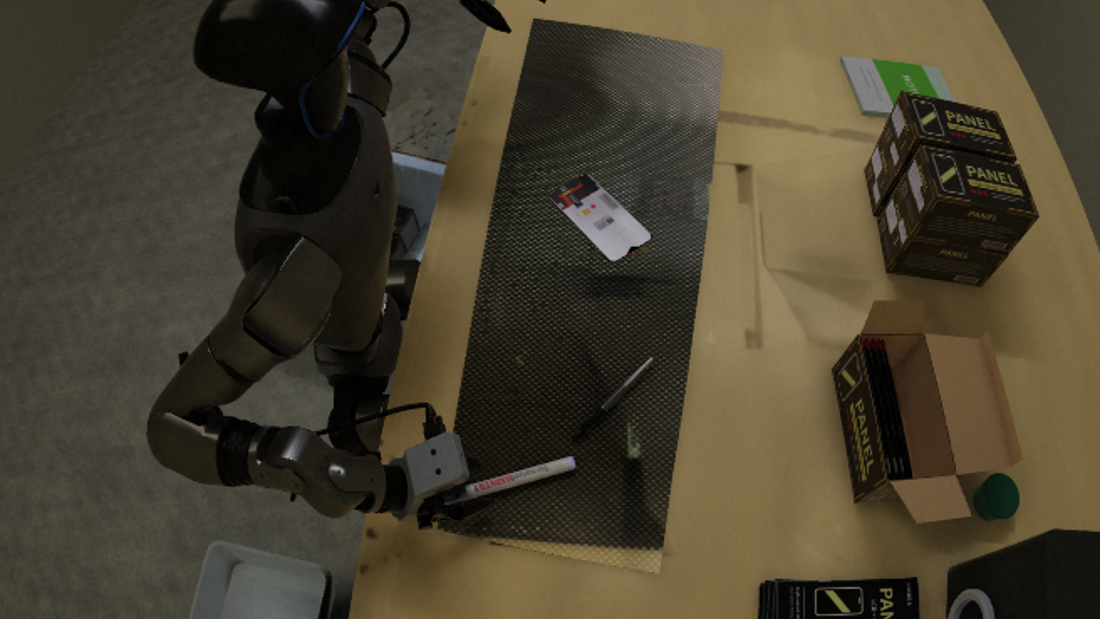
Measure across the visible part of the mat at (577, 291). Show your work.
Actual size ≈ 28.6 cm
Edges: (479, 275), (695, 311)
Apparent size = √((695 - 479)² + (311 - 275)²) = 219 px
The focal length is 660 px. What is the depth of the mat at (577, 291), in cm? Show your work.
Depth = focal length × actual size / apparent size = 660 × 28.6 / 219 = 86.2 cm
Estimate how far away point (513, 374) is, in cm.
80.0
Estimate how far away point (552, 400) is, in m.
0.784
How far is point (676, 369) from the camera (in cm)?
79.5
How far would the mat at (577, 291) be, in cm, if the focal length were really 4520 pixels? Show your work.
Depth = focal length × actual size / apparent size = 4520 × 28.6 / 219 = 590.3 cm
